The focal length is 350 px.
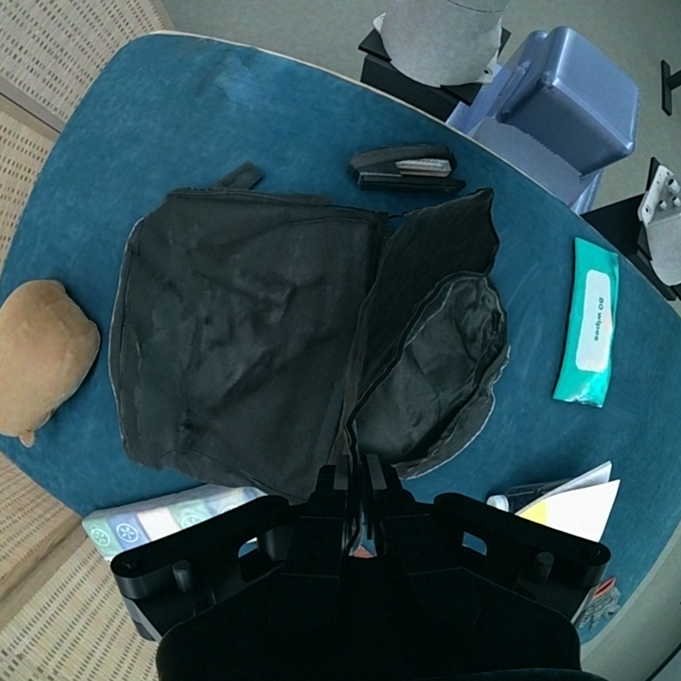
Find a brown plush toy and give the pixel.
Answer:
[55, 333]

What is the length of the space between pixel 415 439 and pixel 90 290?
43.4 centimetres

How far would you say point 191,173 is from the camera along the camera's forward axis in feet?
1.189

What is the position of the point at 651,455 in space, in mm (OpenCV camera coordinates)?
(564, 207, 435)

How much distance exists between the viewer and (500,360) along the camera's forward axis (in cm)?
35.3

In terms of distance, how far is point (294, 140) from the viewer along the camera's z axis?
366 millimetres

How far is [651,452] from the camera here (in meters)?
0.434

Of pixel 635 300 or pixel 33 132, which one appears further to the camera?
pixel 33 132

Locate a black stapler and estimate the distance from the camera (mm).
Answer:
[384,170], 348 mm

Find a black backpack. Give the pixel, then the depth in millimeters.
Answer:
[272,319], 304 millimeters

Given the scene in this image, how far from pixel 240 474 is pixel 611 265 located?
21.24 inches

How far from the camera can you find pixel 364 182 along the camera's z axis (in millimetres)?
348

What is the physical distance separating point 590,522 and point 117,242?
2.379 feet

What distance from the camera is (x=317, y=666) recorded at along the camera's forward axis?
4.1 centimetres

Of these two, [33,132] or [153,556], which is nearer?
[153,556]

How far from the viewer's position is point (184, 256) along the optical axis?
0.320m

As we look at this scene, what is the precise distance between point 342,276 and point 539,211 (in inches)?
12.14

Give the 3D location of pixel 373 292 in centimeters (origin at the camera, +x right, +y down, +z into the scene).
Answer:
(2.1, -3.0, 21.7)

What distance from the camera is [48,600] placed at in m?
0.348

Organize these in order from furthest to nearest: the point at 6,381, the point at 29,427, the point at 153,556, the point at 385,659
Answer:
the point at 29,427 → the point at 6,381 → the point at 153,556 → the point at 385,659
